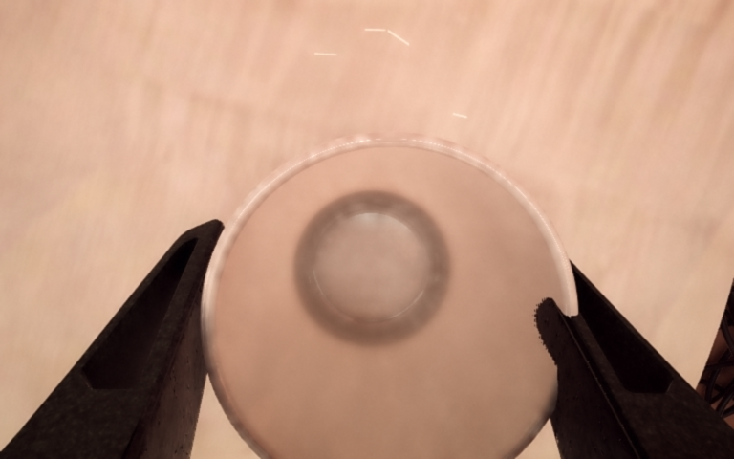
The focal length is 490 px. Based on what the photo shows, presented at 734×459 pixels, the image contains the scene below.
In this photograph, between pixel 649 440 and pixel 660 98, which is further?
pixel 660 98

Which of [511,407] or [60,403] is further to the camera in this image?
[511,407]

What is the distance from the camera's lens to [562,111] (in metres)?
0.22

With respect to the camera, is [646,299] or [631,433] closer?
[631,433]

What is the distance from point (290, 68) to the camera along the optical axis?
0.696 feet

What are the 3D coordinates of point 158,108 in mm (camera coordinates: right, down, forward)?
(-90, -52, 211)

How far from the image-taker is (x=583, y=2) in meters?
0.22

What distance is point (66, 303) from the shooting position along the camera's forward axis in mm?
214

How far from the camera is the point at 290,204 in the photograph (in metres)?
0.12

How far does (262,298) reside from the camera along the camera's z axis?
0.13m

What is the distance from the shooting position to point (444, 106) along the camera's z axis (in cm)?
21.6

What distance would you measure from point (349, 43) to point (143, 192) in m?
0.11

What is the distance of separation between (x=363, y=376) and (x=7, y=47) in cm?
20.2

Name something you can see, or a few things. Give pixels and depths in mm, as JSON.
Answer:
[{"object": "white cup without handle", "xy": [333, 354], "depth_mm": 164}]

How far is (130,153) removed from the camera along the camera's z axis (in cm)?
21.1

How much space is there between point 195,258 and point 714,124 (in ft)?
0.77

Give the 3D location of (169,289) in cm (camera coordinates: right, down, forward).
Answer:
(-4.2, 1.3, 10.4)

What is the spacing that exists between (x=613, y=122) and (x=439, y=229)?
4.10 inches
